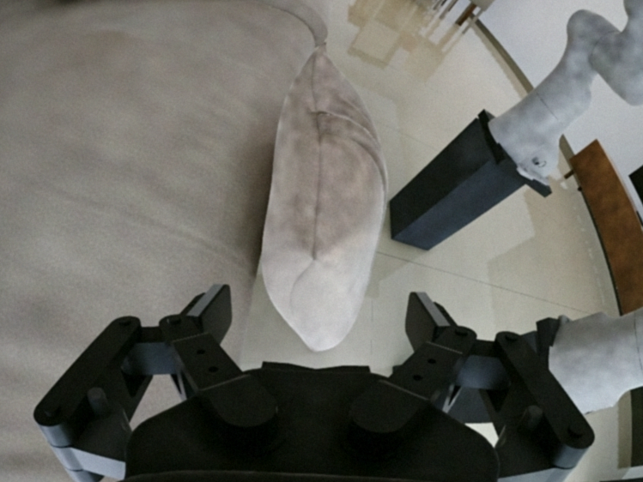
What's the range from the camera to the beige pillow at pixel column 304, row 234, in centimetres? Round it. Approx. 19 centimeters.
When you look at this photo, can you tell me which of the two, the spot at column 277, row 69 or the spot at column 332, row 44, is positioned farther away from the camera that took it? The spot at column 332, row 44.
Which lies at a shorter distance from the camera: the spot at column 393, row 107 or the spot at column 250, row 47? The spot at column 250, row 47.
